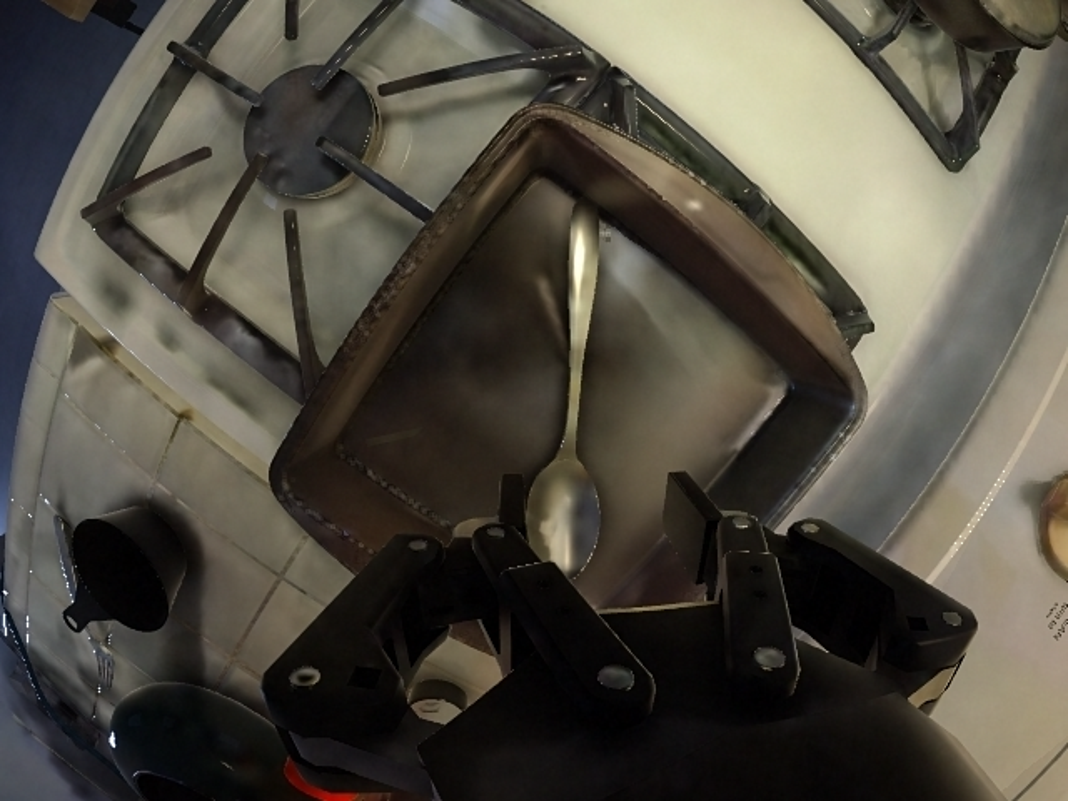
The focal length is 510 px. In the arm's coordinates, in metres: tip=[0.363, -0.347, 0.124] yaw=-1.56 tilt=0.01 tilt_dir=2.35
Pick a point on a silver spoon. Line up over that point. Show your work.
Silver spoon: pixel (569, 541)
Where the gripper would land: (567, 423)
Offset right in the image ~ 0.003 m
Offset up in the image ~ -0.066 m
Image right, in the arm's axes = (cos(yaw), sin(yaw)) = (cos(-1.56), sin(-1.56)) = (0.011, -1.000)
Image up, in the arm's axes = (-sin(yaw), cos(yaw)) = (1.000, 0.011)
Move = offset right * image right + offset up * image up = 0.003 * (0.011, -1.000) + (-0.066) * (1.000, 0.011) = (-0.066, -0.004) m
Goal = tip + move = (0.363, -0.347) + (-0.066, -0.004) = (0.297, -0.351) m
Length of the move = sqrt((-0.066)**2 + (-0.004)**2) = 0.066 m
Lined up to begin with (within 0.02 m)? 0.066 >= 0.02, so no
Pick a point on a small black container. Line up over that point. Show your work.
Small black container: pixel (112, 563)
Where the gripper would land: (567, 423)
Offset right in the image ~ -0.328 m
Offset up in the image ~ -0.117 m
Image right, in the arm's axes = (cos(yaw), sin(yaw)) = (cos(-1.56), sin(-1.56)) = (0.011, -1.000)
Image up, in the arm's axes = (-sin(yaw), cos(yaw)) = (1.000, 0.011)
Move = offset right * image right + offset up * image up = -0.328 * (0.011, -1.000) + (-0.117) * (1.000, 0.011) = (-0.121, 0.327) m
Goal = tip + move = (0.363, -0.347) + (-0.121, 0.327) = (0.242, -0.020) m
Length of the move = sqrt((-0.121)**2 + 0.327**2) = 0.349 m
Lined up to begin with (within 0.02 m)? 0.349 >= 0.02, so no
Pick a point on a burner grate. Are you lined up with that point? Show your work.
Burner grate: pixel (297, 382)
Where the gripper would land: (567, 423)
Offset right in the image ~ -0.150 m
Offset up in the image ~ 0.014 m
Image right, in the arm's axes = (cos(yaw), sin(yaw)) = (cos(-1.56), sin(-1.56)) = (0.011, -1.000)
Image up, in the arm's axes = (-sin(yaw), cos(yaw)) = (1.000, 0.011)
Move = offset right * image right + offset up * image up = -0.150 * (0.011, -1.000) + 0.014 * (1.000, 0.011) = (0.012, 0.150) m
Goal = tip + move = (0.363, -0.347) + (0.012, 0.150) = (0.375, -0.197) m
Length of the move = sqrt(0.012**2 + 0.150**2) = 0.150 m
Lined up (within 0.02 m)? 0.150 >= 0.02, so no
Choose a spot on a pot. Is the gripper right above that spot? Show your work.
Pot: pixel (958, 14)
Where the gripper would land: (567, 423)
Offset right in the image ~ 0.253 m
Offset up in the image ~ 0.273 m
Image right, in the arm's axes = (cos(yaw), sin(yaw)) = (cos(-1.56), sin(-1.56)) = (0.011, -1.000)
Image up, in the arm's axes = (-sin(yaw), cos(yaw)) = (1.000, 0.011)
Move = offset right * image right + offset up * image up = 0.253 * (0.011, -1.000) + 0.273 * (1.000, 0.011) = (0.276, -0.250) m
Goal = tip + move = (0.363, -0.347) + (0.276, -0.250) = (0.639, -0.597) m
Length of the move = sqrt(0.276**2 + (-0.250)**2) = 0.372 m
Lined up (within 0.02 m)? 0.372 >= 0.02, so no
